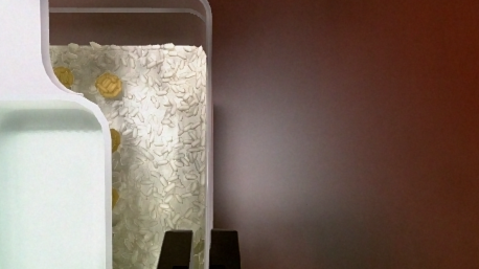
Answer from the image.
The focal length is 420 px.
How should I move, left or right, to get my gripper in line with the white plastic scoop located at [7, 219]? Format: JSON
Answer: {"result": "left"}
How far ahead of the fingertips is the white plastic scoop, measured along the gripper's pointing direction, in meters? Format: JSON
Answer: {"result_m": 0.011}
